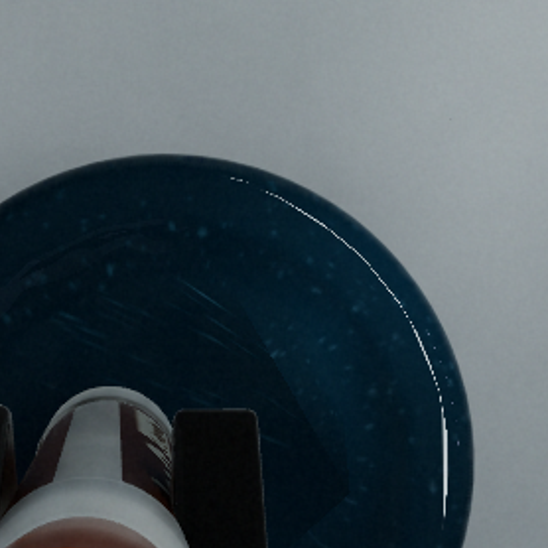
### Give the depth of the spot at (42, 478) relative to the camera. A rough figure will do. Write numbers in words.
Five inches.

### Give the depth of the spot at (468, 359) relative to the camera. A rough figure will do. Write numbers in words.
Twelve inches.

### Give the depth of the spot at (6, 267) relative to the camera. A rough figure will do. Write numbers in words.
Nine inches.

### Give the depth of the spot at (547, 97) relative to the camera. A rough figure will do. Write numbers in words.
Thirteen inches.

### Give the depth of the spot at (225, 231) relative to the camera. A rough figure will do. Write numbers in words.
Nine inches.

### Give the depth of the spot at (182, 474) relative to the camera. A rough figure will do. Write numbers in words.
Five inches.

